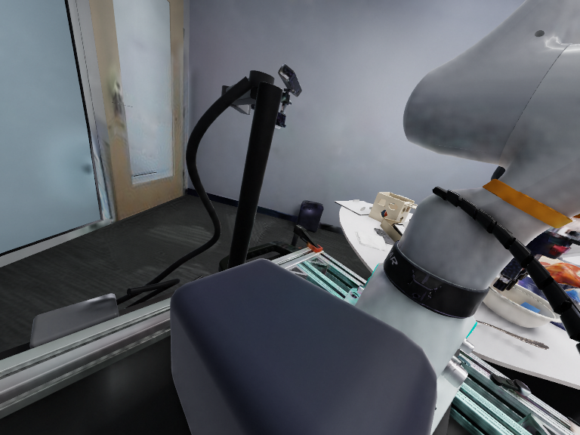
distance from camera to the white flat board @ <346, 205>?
Depth: 115.4 cm.
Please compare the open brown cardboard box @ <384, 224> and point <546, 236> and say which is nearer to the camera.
Point <546, 236> is in front.
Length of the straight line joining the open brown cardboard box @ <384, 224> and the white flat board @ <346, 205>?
Estimated: 28.4 cm.
